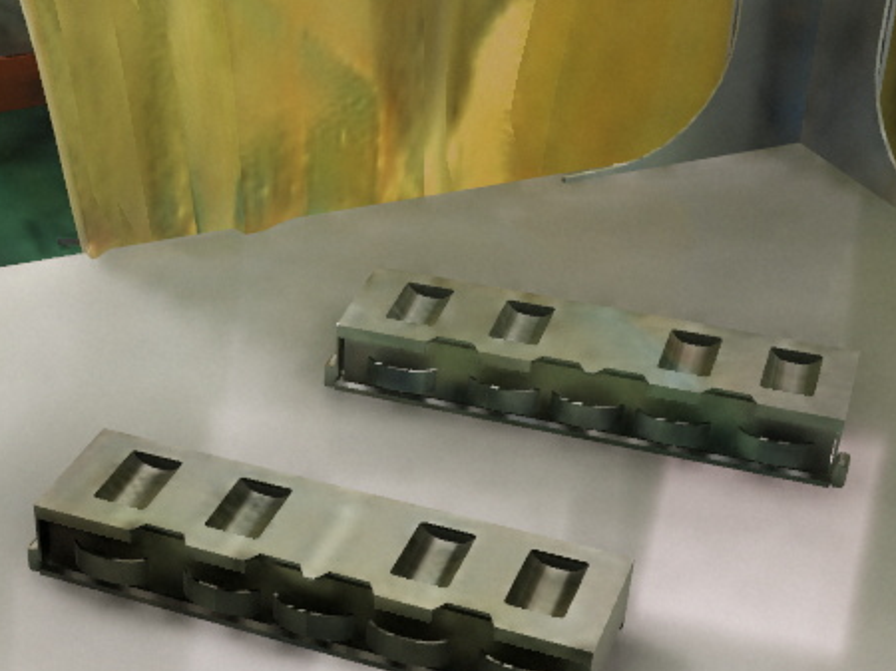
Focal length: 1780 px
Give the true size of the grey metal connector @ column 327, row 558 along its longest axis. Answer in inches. around 4.5 inches
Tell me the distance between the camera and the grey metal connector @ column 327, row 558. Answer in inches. around 13.4 inches
